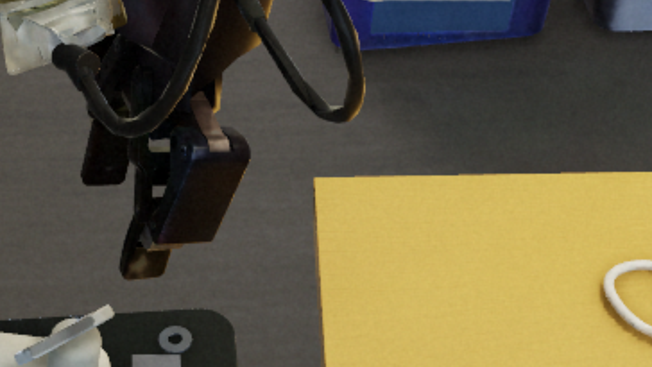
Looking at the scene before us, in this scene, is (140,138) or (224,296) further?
(224,296)

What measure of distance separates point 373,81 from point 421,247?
5.494 feet

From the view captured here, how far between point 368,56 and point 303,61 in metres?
0.130

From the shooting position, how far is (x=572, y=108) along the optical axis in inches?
96.27

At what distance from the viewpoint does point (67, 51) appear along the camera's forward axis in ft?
1.326

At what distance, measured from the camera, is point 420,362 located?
0.765m

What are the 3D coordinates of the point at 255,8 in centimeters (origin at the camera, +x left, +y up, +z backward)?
(2.6, 6.5, -46.7)

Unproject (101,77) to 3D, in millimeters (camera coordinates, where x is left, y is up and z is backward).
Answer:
(102, 48, -568)

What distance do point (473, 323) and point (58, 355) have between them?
0.890ft

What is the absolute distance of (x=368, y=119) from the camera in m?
2.410

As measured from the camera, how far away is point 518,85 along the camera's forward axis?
249.1cm

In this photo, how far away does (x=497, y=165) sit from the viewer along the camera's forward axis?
2.327 meters

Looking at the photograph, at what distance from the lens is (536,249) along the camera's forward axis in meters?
0.835

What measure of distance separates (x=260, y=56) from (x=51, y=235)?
61.5 cm

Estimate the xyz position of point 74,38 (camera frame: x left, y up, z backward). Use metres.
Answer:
(0.083, 0.048, -0.409)

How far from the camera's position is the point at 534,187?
0.877m

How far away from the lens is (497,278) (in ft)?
2.677

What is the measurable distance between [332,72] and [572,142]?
0.484 metres

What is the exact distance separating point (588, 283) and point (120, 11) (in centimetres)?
47.2
